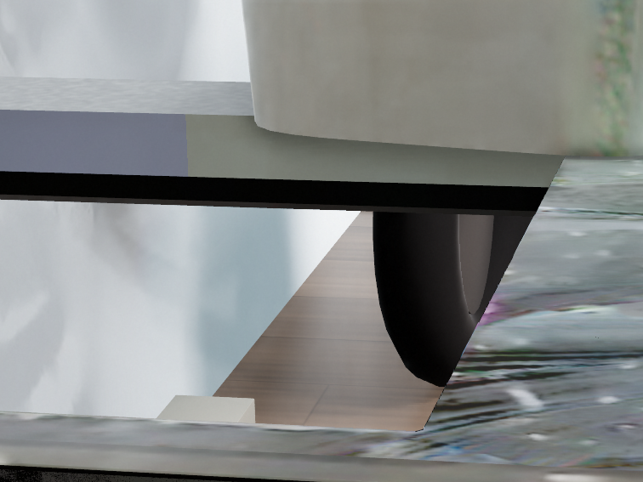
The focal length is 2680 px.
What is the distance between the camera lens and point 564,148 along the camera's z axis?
1143mm

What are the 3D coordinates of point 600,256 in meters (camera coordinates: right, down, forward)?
(0.104, 0.006, 1.002)

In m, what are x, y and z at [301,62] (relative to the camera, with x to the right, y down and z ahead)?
(-0.009, -0.078, 1.178)

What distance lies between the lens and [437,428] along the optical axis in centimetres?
83.2

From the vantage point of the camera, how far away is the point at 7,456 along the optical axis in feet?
2.27

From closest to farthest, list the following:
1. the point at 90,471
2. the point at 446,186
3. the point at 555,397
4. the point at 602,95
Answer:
1. the point at 90,471
2. the point at 555,397
3. the point at 602,95
4. the point at 446,186

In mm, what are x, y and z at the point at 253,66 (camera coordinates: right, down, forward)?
(-31, -78, 1199)

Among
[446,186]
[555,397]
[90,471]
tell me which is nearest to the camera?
[90,471]

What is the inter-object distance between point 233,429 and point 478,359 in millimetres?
100

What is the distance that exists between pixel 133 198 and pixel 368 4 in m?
0.17

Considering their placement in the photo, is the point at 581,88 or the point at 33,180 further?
the point at 33,180

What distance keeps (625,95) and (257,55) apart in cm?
17.0

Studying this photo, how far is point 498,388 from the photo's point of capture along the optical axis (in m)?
0.87

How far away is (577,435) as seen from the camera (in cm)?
82.2

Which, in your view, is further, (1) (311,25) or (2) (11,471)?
(1) (311,25)

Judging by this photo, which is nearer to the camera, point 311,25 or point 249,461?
point 249,461

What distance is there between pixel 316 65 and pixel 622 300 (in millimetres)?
268

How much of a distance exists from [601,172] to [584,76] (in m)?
0.04

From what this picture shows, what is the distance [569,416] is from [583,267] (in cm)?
15.8

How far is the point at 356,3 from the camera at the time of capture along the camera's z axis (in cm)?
115.7

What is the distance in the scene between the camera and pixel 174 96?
4.168 feet

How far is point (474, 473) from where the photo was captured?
67.0 centimetres

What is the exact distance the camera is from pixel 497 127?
1.15 m
